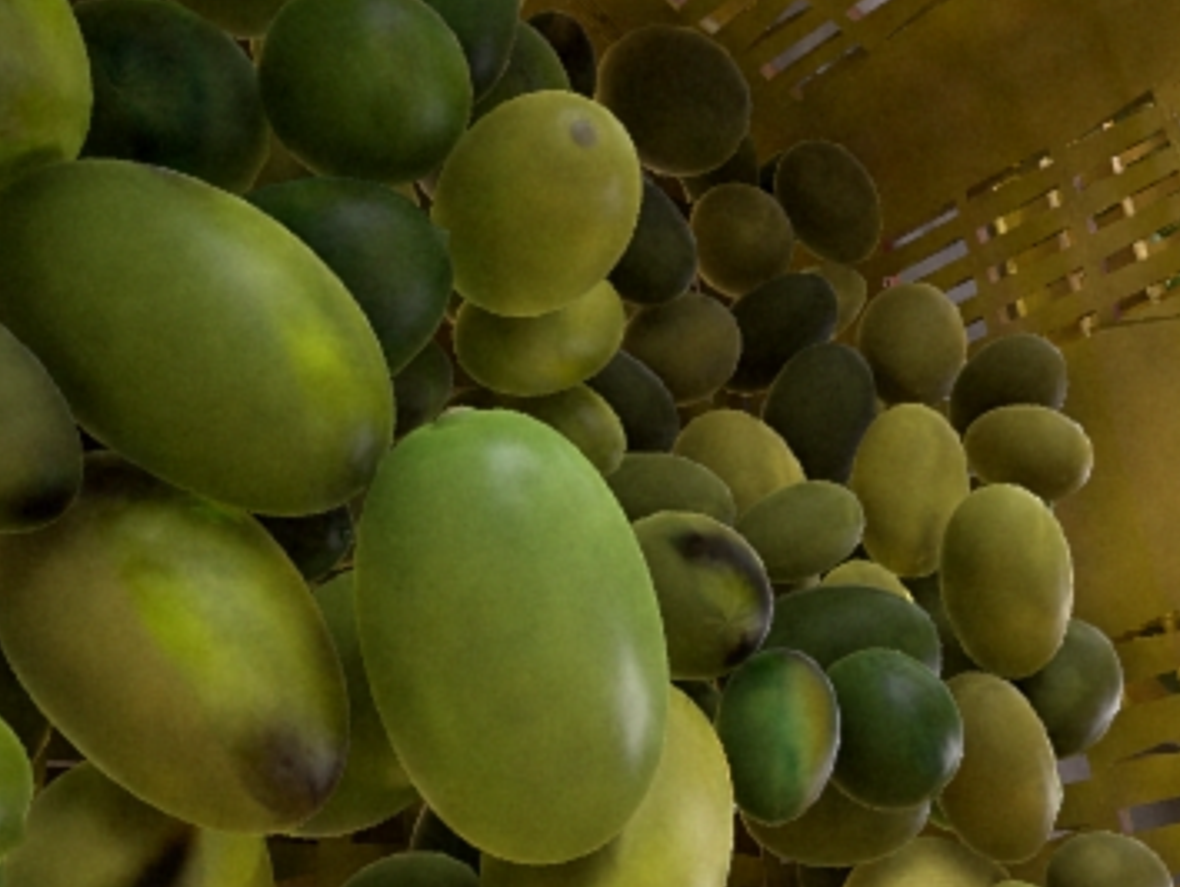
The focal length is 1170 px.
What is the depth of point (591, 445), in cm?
27.5
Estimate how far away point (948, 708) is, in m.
0.245
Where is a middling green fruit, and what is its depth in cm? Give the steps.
Pixel: (298, 408)
Opposite edges: (112, 449), (259, 213)
Size in pixels = sqrt((259 - 112)^2 + (449 - 213)^2) = 278 px
True size: about 3.9 cm
Depth = focal length * true size / size in pixels = 1170 * 3.9 / 278 = 16.4 cm
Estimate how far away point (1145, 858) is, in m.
0.290
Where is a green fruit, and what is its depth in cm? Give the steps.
Pixel: (501, 688)
Opposite edges: (454, 406), (567, 859)
Size in pixels = sqrt((567 - 454)^2 + (859 - 406)^2) = 467 px
True size: about 6.7 cm
Depth = focal length * true size / size in pixels = 1170 * 6.7 / 467 = 16.8 cm
